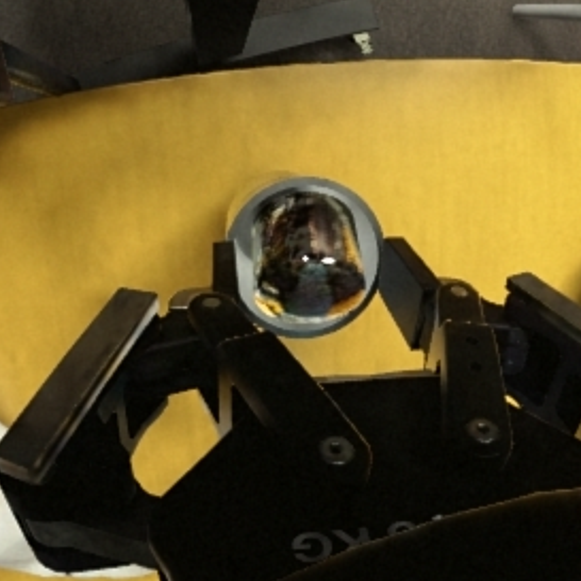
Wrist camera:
[request] Not the pixel distance, the real one: how far is the surface at column 322, row 205 from the surface at column 524, row 196?
[reply] 6.5 inches.
[request] Not the pixel distance, the real one: how far is the surface at column 79, row 181 from the surface at column 307, row 26?
[reply] 29.3 inches.
[request] Not the pixel distance, the real one: how far is the surface at column 237, row 554 from the surface at column 207, row 362?
[reply] 2.4 inches.
[request] Does the surface at column 307, row 26 or the surface at column 32, row 441 sit farther from the camera?
[reply] The surface at column 307, row 26.
[request] Please report the distance between the lens and the surface at column 207, row 362.
[reply] 4.9 inches.
[request] Need to know the nearer one: the surface at column 322, row 205 or the surface at column 79, row 181.
[reply] The surface at column 322, row 205.
